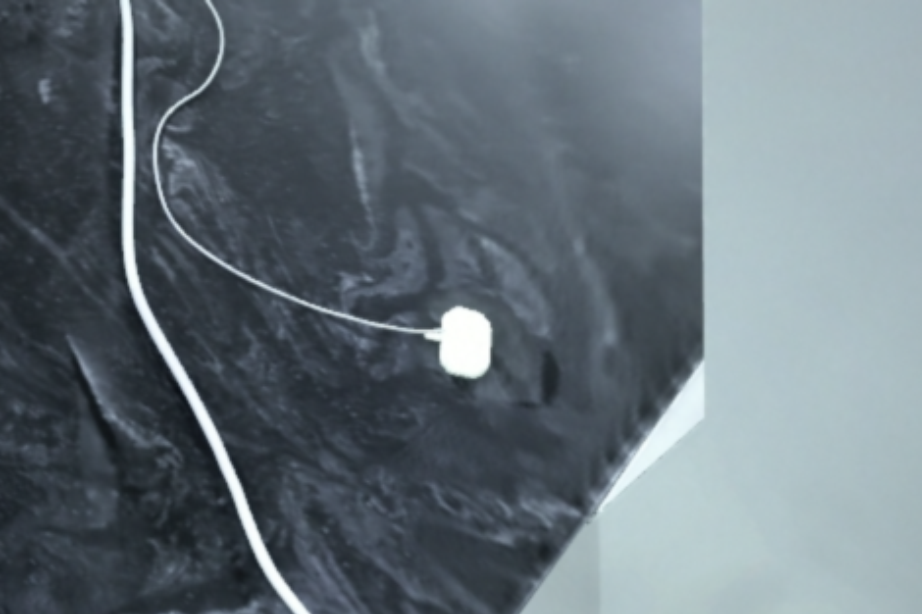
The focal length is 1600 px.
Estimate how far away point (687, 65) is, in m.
1.50
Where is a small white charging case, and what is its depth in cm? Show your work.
Position in the image: (463, 330)
Edge pixels: (441, 318), (488, 368)
Size in the image = sqrt((488 - 441)^2 + (368 - 318)^2) = 69 px
Real size ≈ 5.5 cm
Depth = focal length * real size / size in the image = 1600 * 5.5 / 69 = 127.5 cm
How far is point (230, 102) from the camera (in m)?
1.31
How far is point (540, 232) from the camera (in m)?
1.35
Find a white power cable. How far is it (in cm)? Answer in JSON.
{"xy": [195, 405], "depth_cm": 115.5}
